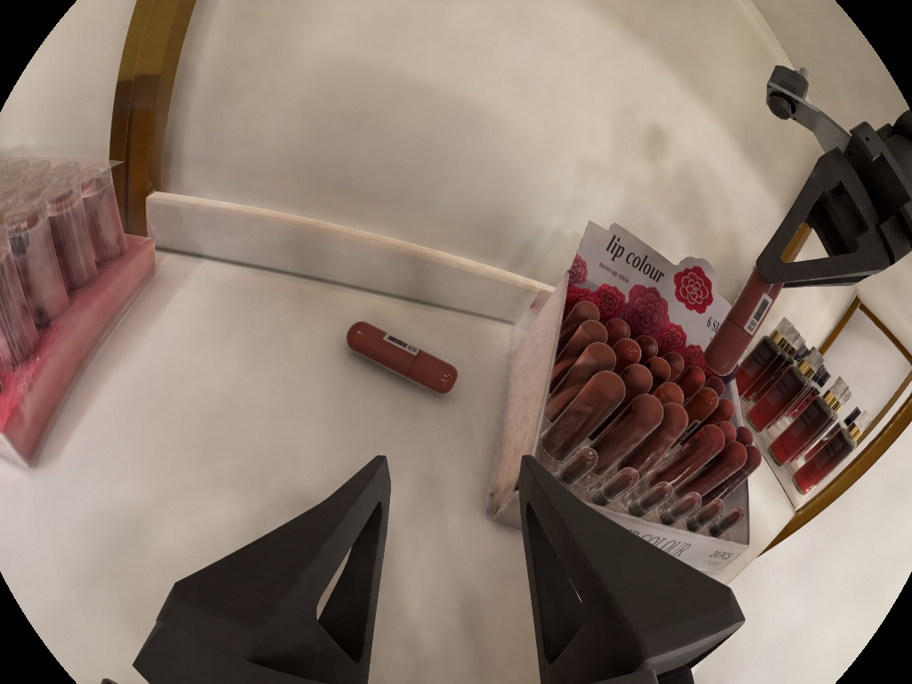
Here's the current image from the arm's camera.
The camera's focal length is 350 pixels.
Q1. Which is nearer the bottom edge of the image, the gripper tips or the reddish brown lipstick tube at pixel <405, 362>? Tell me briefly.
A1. The gripper tips are closer to the bottom edge than the reddish brown lipstick tube at pixel <405, 362>.

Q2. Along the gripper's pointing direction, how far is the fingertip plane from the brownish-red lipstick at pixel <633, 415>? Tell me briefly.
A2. The brownish-red lipstick at pixel <633, 415> is 6.5 cm ahead.

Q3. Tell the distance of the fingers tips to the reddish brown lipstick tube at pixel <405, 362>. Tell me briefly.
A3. I estimate 12.4 cm.

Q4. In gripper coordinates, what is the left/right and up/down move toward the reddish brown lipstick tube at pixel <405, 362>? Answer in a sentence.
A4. Move the gripper 3.2 cm to the left and 2.0 cm down.

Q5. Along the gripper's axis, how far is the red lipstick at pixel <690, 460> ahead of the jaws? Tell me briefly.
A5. Close to 6.3 cm.

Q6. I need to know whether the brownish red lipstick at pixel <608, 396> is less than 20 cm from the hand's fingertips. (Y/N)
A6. Y

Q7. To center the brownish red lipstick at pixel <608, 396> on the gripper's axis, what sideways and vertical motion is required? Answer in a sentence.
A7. It's 8.0 cm to the right and 1.4 cm down in the gripper's frame.

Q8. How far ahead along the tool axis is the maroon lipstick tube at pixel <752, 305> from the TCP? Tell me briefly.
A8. 6.1 cm along the approach axis.

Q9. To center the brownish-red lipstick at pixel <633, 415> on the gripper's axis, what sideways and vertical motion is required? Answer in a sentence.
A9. It's 9.9 cm to the right and 2.8 cm down in the gripper's frame.

